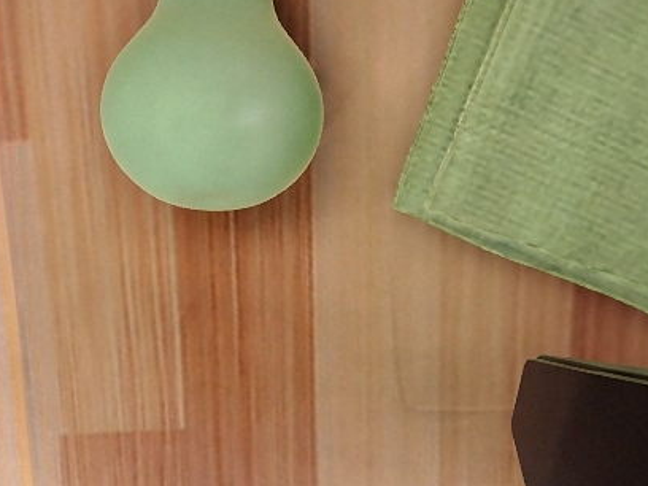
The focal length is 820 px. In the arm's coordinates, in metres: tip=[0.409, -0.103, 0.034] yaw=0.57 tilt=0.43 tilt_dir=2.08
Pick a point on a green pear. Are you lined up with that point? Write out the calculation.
Green pear: pixel (248, 110)
Going straight down, the gripper lands at: (263, 224)
Error right in the picture ≈ -0.001 m
Error up in the picture ≈ 0.028 m
Picture right, in the arm's axes = (cos(yaw), sin(yaw)) = (cos(0.57), sin(0.57)) = (0.842, 0.540)
Picture up, in the arm's axes = (-sin(yaw), cos(yaw)) = (-0.540, 0.842)
Move = error right * picture right + error up * picture up = -0.001 * (0.842, 0.540) + 0.028 * (-0.540, 0.842) = (-0.016, 0.023) m
New position = tip + move = (0.409, -0.103) + (-0.016, 0.023) = (0.393, -0.080) m
Distance to move = sqrt((-0.016)^2 + 0.023^2) = 0.028 m
Lined up (within 0.02 m)? 0.028 >= 0.02, so no
